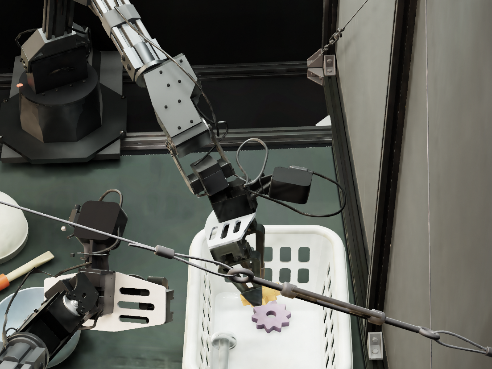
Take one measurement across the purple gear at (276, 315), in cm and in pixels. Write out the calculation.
Physical size ≈ 5.0 cm
Opposite edges: (256, 323), (290, 311)
Size in the image = √((290 − 256)² + (323 − 311)²) = 36 px
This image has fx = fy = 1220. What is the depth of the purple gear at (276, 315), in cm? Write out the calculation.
Distance from the camera = focal length × physical size ÷ size in the image = 1220 × 5.0 ÷ 36 = 169.4 cm
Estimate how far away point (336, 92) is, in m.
1.995
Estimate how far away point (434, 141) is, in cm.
118.8
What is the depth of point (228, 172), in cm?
145.6
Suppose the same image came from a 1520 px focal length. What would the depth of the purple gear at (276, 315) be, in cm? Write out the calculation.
Distance from the camera = focal length × physical size ÷ size in the image = 1520 × 5.0 ÷ 36 = 211.1 cm
